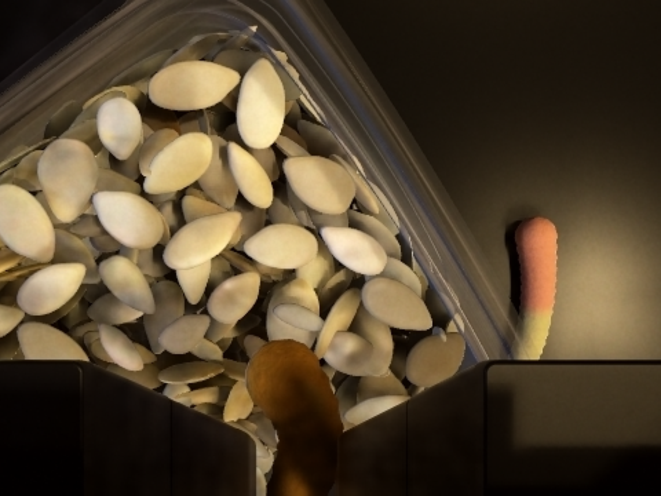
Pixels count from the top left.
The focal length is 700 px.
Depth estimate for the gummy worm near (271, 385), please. 4.1 inches
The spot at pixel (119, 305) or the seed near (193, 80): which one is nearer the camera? The seed near (193, 80)
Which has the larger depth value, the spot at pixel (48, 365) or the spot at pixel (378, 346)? The spot at pixel (378, 346)
